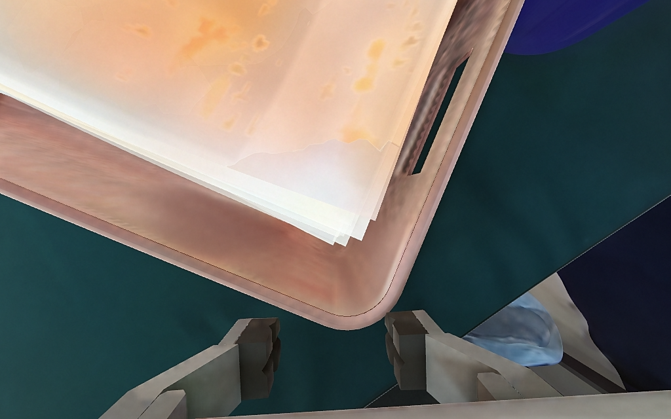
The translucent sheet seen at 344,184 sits 5 cm from the camera.
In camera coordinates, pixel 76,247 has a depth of 17 cm.
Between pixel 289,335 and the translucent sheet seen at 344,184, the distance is 16 cm.
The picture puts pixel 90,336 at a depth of 17 cm.
